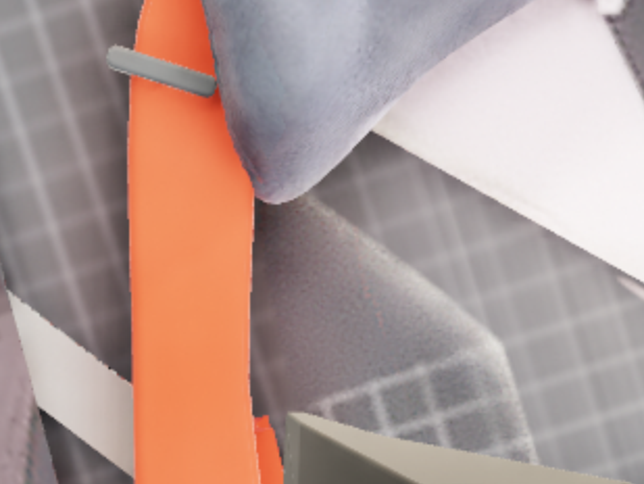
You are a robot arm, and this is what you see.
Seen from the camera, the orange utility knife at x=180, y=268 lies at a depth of 0.225m.
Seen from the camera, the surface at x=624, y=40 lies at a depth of 0.246m.
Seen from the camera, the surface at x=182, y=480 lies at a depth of 0.229m.
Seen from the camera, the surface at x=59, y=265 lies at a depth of 0.241m.
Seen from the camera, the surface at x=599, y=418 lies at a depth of 0.258m.
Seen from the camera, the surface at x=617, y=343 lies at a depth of 0.257m.
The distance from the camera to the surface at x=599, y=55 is 0.247m.
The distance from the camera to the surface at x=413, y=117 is 0.244m.
